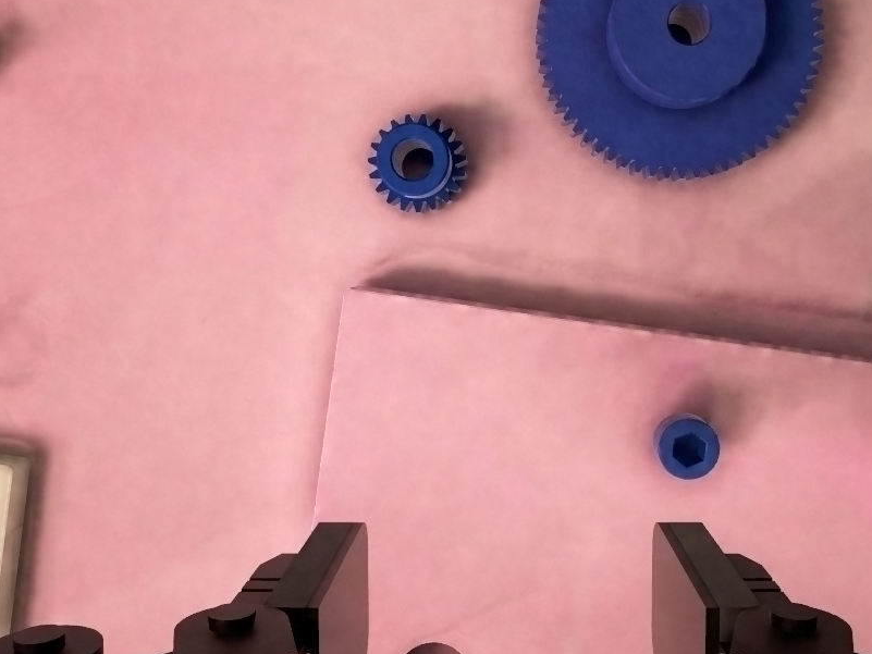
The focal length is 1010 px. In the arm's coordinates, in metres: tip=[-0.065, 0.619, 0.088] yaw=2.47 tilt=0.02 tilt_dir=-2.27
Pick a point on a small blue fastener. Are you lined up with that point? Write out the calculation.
Small blue fastener: pixel (687, 447)
Going straight down, the gripper lands at: (507, 491)
Gap right in the picture ≈ 0.036 m
Gap up in the picture ≈ 0.011 m
Picture right, in the arm's axes = (cos(yaw), sin(yaw)) = (cos(2.47), sin(2.47)) = (-0.783, 0.622)
Picture up, in the arm's axes = (-sin(yaw), cos(yaw)) = (-0.622, -0.783)
Move = gap right · picture right + gap up · picture up = 0.036 · (-0.783, 0.622) + 0.011 · (-0.622, -0.783) = (-0.035, 0.014) m
New position = tip + move = (-0.065, 0.619) + (-0.035, 0.014) = (-0.100, 0.633) m
Length of the move = √((-0.035)² + 0.014²) = 0.038 m
Lined up (within 0.02 m)? 0.038 ≥ 0.02, so no
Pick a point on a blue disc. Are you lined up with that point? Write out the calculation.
Blue disc: pixel (610, 54)
Going straight down, the gripper lands at: (507, 491)
Gap right in the picture ≈ 0.021 m
Gap up in the picture ≈ 0.092 m
Picture right, in the arm's axes = (cos(yaw), sin(yaw)) = (cos(2.47), sin(2.47)) = (-0.783, 0.622)
Picture up, in the arm's axes = (-sin(yaw), cos(yaw)) = (-0.622, -0.783)
Move = gap right · picture right + gap up · picture up = 0.021 · (-0.783, 0.622) + 0.092 · (-0.622, -0.783) = (-0.074, -0.059) m
New position = tip + move = (-0.065, 0.619) + (-0.074, -0.059) = (-0.139, 0.560) m
Length of the move = √((-0.074)² + (-0.059)²) = 0.095 m
Lined up (within 0.02 m)? 0.095 ≥ 0.02, so no
